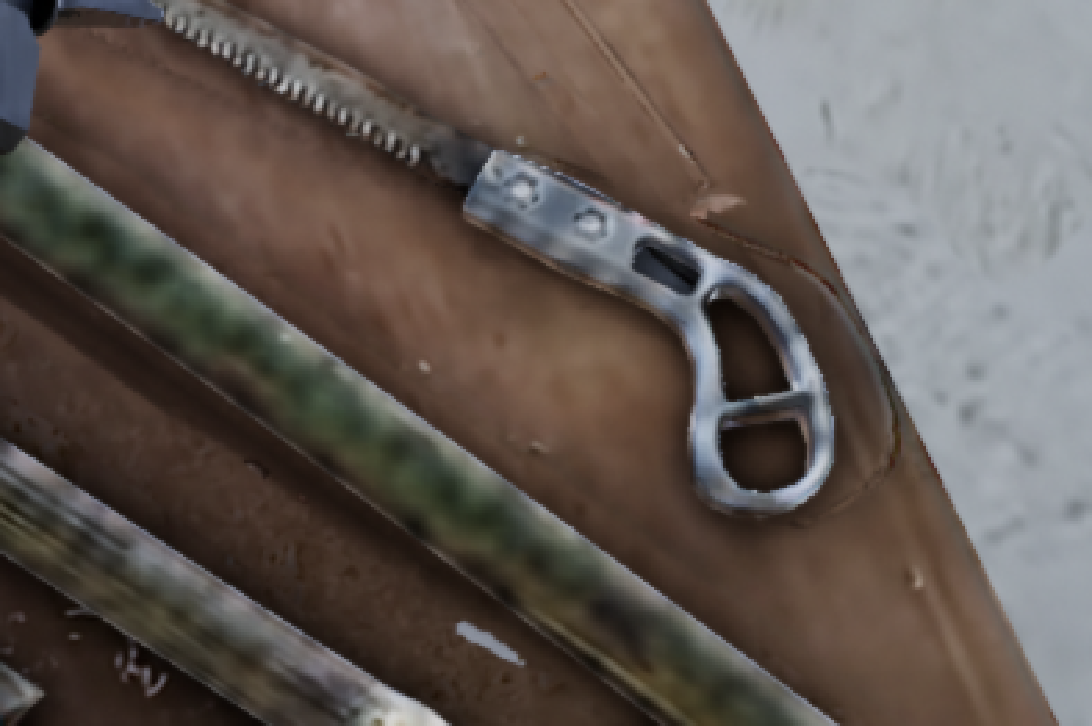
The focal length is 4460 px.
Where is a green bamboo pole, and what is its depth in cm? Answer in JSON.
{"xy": [173, 292], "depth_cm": 134.5}
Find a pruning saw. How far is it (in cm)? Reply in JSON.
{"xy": [564, 217], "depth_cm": 138.1}
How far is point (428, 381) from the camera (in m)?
1.377
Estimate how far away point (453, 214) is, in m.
1.396
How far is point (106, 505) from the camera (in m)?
1.353
